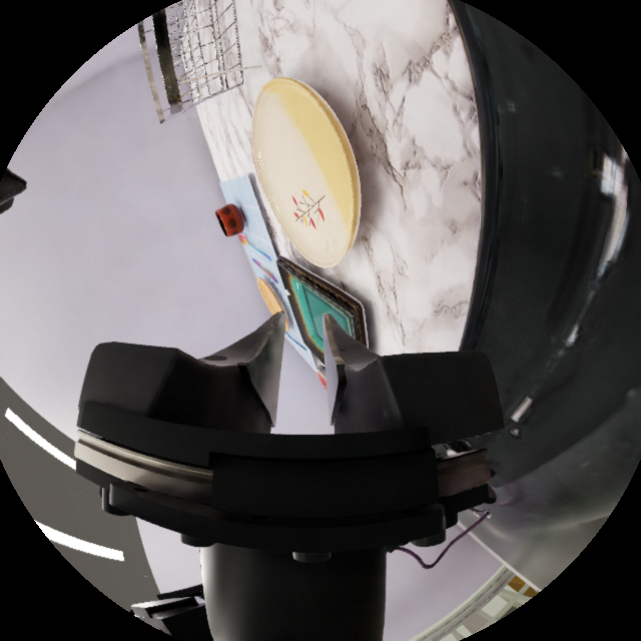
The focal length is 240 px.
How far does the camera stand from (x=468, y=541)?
1.067 feet

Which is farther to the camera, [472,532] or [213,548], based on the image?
[472,532]

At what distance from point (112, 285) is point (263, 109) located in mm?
706

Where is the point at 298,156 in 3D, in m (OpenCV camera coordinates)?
(-0.021, -0.157, 0.193)

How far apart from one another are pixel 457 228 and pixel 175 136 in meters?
0.764

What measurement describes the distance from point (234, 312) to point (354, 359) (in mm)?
844

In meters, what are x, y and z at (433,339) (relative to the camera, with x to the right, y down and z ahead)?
(0.105, 0.017, 0.208)

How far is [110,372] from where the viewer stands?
0.030 metres

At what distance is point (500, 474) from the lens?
7.25 inches

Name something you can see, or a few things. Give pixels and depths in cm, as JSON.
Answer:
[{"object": "metal dish rack", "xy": [176, 97], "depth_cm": 13.3}]

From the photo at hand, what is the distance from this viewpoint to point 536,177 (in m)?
0.066

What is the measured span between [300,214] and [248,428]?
24.5 cm

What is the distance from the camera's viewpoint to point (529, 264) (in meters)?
0.095

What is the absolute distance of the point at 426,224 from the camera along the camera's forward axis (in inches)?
5.90

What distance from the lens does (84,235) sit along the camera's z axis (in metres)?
0.430

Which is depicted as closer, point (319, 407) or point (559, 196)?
point (559, 196)

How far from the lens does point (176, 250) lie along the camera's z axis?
637 millimetres

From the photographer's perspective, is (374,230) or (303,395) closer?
(374,230)
